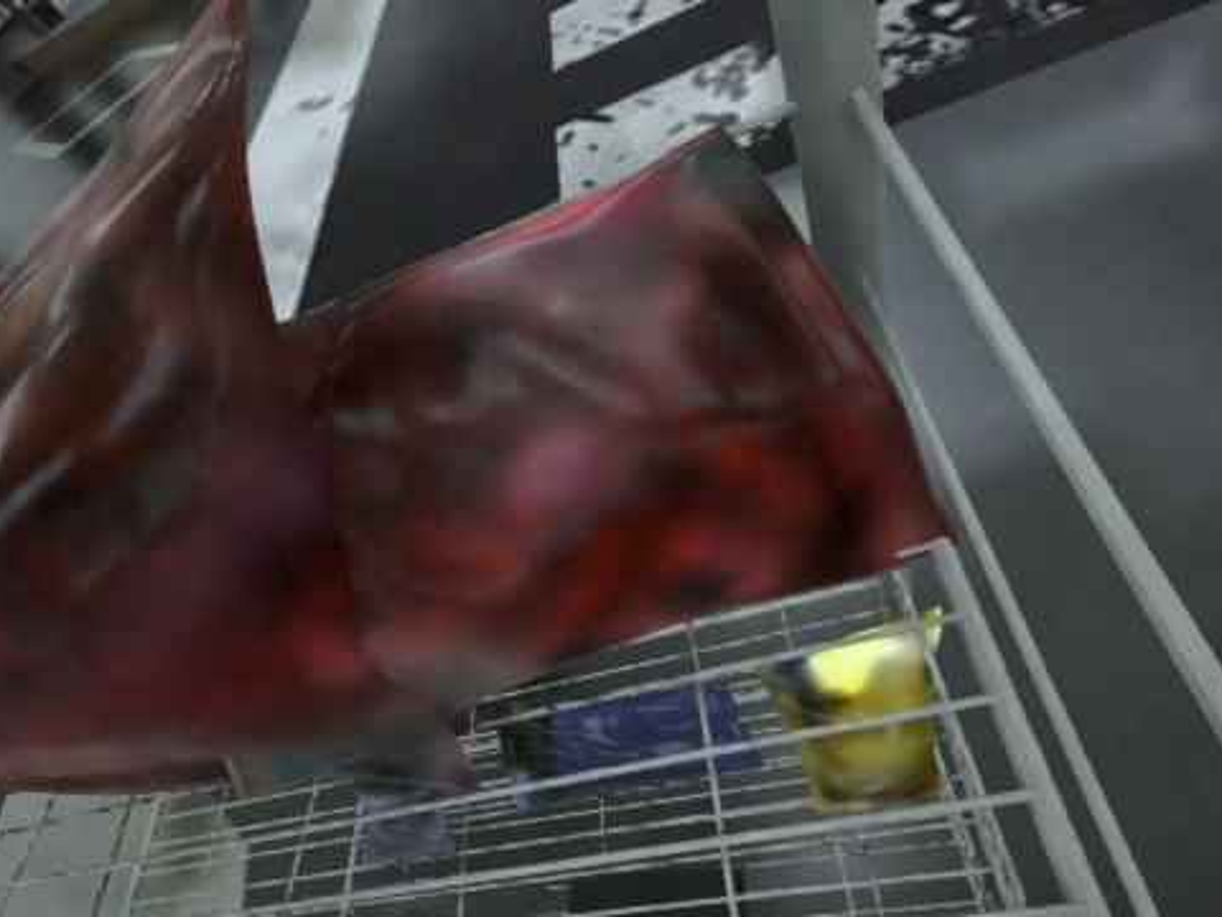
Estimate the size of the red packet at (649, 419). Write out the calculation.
Real size ~ 15.1 cm
Endpoints: (345, 555), (860, 326)
Size in pixels = sqrt((860 - 345)**2 + (555 - 326)**2) = 564 px
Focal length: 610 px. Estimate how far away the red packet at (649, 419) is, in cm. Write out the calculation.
Distance from the camera = focal length * real size / size in pixels = 610 * 15.1 / 564 = 16.3 cm
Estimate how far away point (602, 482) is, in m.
0.162
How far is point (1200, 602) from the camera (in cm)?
68.0
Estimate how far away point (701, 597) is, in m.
0.178
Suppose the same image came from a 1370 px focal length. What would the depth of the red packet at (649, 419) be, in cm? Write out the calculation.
Distance from the camera = focal length * real size / size in pixels = 1370 * 15.1 / 564 = 36.7 cm
